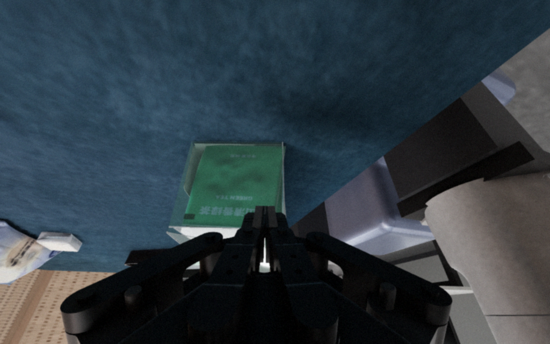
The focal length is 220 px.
distance camera the small white tissue pack at 69,244
(in centimetres) Answer in JSON.
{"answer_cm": 45.7}
the camera and pixel 106,213 more than 20 centimetres apart? Answer in JSON.
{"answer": true}
From the camera's point of view, which is nearer: pixel 176,77 or pixel 74,259? Answer in JSON.
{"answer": "pixel 176,77"}
Tell me the distance from the viewpoint to pixel 14,43. (in centimetres) Answer in JSON.
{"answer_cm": 14.4}
